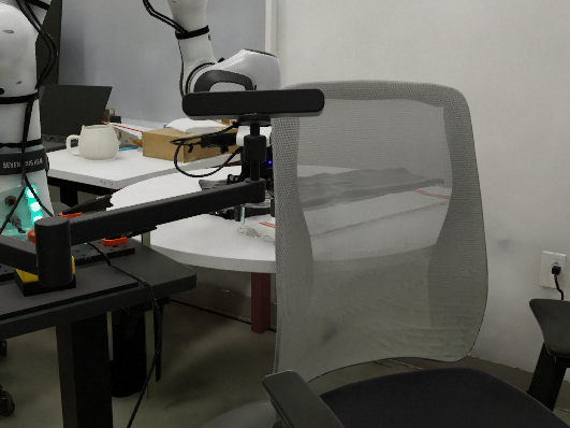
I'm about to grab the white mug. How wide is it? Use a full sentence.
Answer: The true width of the white mug is 0.16 meters.
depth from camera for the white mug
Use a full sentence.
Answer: The white mug has a depth from the camera of 2.17 meters.
